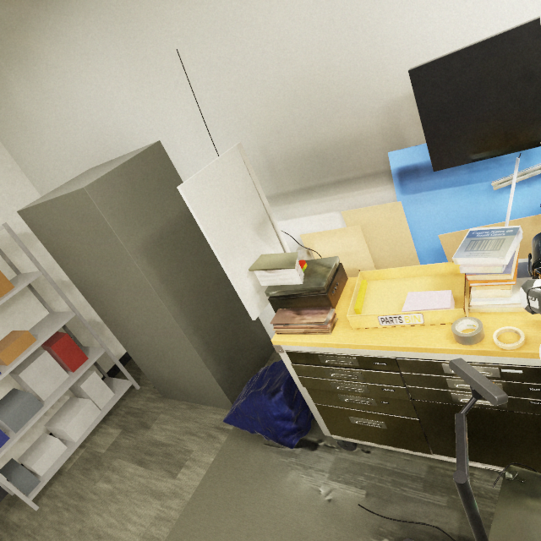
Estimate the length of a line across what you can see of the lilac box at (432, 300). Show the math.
True span ≈ 19.6 cm
Opposite edges: (405, 302), (453, 299)
Apparent span = √((453 − 405)² + (302 − 299)²) = 48 px
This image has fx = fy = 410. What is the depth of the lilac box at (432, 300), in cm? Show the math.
Depth = focal length × true span / apparent span = 410 × 19.6 / 48 = 167.4 cm
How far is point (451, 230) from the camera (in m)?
2.190
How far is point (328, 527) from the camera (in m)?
2.195
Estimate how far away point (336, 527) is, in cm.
217.9
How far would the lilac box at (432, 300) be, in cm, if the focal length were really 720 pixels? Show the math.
Depth = focal length × true span / apparent span = 720 × 19.6 / 48 = 294.0 cm
